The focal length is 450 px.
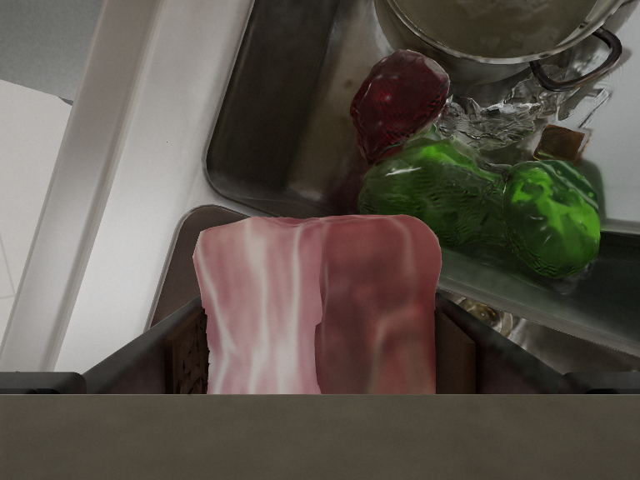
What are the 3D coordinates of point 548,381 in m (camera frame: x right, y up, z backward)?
(0.039, -0.024, -0.078)

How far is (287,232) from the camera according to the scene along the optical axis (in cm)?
13.0

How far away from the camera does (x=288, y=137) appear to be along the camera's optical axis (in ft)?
1.706

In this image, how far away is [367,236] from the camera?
0.418 feet

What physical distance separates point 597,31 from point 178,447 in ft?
1.711

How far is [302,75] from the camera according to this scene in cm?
48.1

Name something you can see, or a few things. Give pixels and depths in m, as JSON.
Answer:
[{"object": "raw meat chunk", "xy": [376, 326], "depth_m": 0.129}]

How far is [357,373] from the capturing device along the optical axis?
12.8cm

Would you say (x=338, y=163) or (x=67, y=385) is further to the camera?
(x=338, y=163)

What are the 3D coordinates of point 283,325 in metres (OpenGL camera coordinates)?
(-0.010, -0.024, -0.129)

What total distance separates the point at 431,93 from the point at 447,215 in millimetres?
124

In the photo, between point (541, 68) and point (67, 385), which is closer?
point (67, 385)

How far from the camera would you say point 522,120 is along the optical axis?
1.548ft

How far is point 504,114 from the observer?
46.4cm

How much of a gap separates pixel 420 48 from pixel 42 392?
482 mm

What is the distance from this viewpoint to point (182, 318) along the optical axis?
11.8 cm

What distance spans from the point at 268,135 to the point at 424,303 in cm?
33.8

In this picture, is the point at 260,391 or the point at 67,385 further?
the point at 260,391
